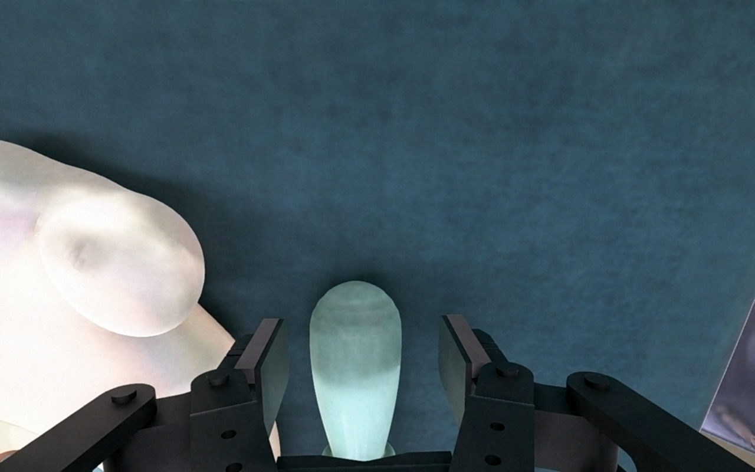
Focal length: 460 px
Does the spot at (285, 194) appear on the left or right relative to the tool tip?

left

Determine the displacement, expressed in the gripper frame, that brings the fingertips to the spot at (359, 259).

0.1 inches to the left, then 0.9 inches up, then 0.9 inches forward

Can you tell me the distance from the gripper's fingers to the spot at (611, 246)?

3.8 inches

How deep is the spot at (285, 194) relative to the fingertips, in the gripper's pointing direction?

0.7 inches

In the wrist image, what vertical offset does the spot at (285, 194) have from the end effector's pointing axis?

1.9 inches up

